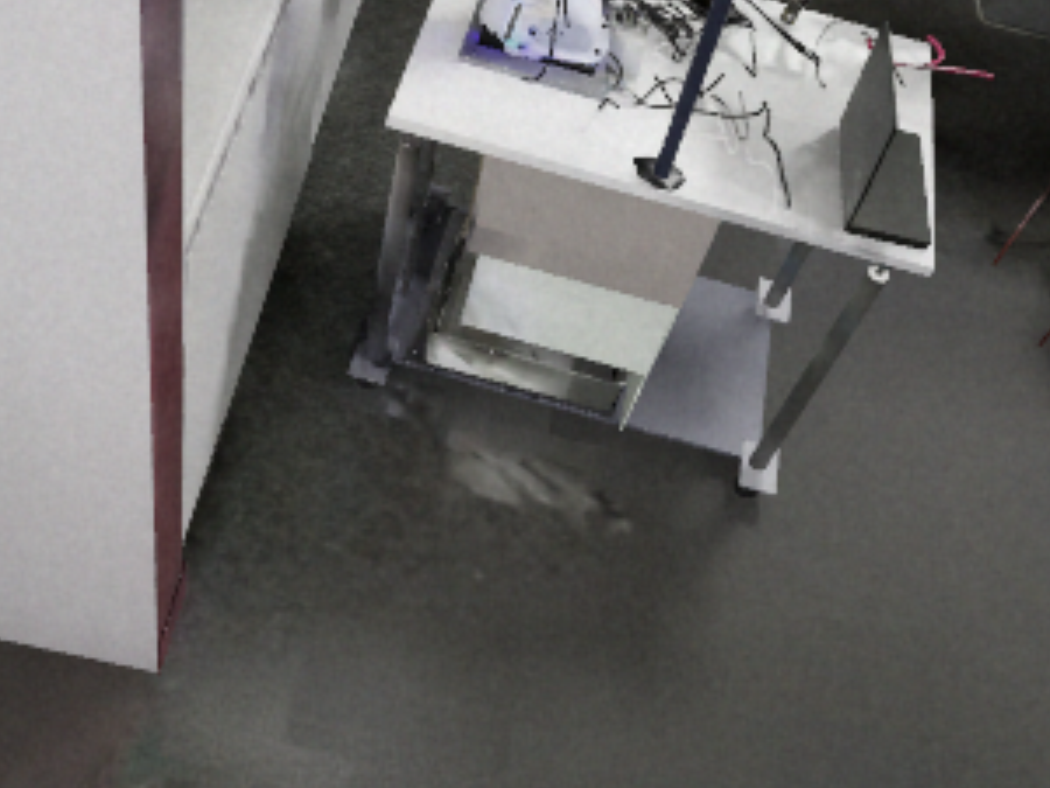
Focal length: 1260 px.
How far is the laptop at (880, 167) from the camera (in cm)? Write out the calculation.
Actual span: about 31.6 cm
Edge pixels: (869, 53), (888, 241)
Apparent span = sqrt((888 - 869)^2 + (241 - 53)^2) = 189 px
Depth = focal length * actual span / apparent span = 1260 * 31.6 / 189 = 210.7 cm
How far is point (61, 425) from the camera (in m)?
1.620
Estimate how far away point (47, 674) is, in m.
2.121
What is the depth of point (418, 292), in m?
2.708
